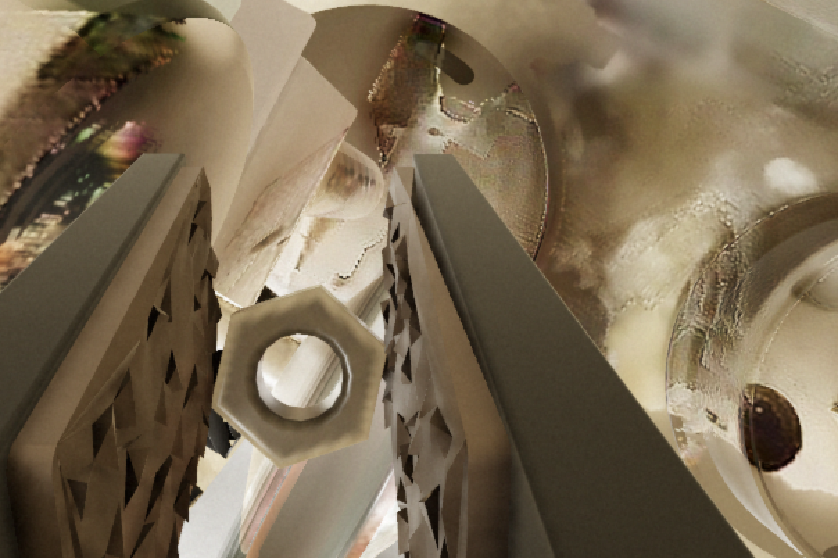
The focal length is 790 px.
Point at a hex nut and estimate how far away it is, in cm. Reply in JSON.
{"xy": [236, 381], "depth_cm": 7.7}
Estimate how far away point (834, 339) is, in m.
1.024
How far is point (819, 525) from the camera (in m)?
1.042
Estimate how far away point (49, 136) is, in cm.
14.2
